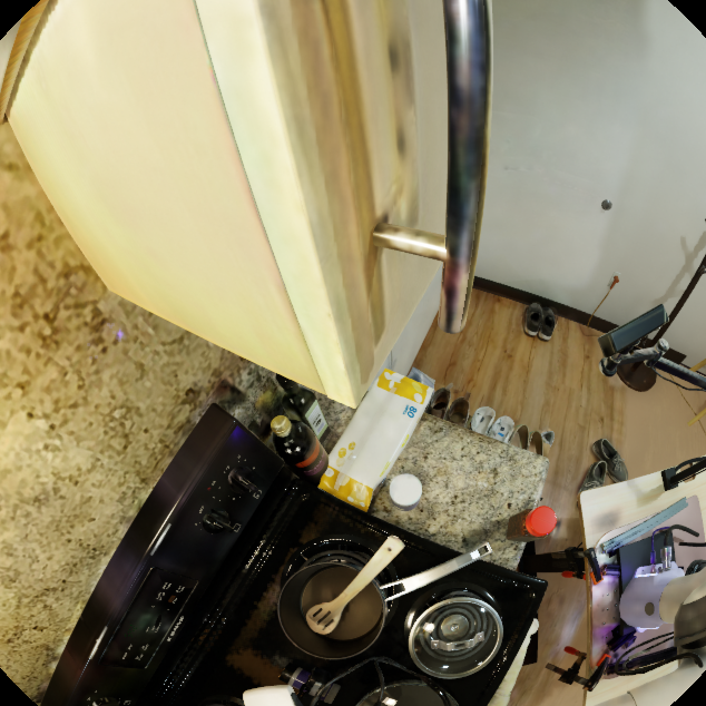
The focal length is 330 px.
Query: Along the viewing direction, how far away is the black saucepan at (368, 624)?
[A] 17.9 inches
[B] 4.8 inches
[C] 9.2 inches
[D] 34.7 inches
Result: A
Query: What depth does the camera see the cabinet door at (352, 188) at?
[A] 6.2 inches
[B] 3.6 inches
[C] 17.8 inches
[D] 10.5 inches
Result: B
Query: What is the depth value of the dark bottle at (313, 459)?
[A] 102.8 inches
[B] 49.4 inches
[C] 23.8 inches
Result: C
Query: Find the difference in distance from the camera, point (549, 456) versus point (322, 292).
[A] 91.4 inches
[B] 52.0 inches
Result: B
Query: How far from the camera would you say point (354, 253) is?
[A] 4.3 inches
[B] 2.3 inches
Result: A
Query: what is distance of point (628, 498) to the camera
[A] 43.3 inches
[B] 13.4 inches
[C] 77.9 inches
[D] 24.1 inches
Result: D
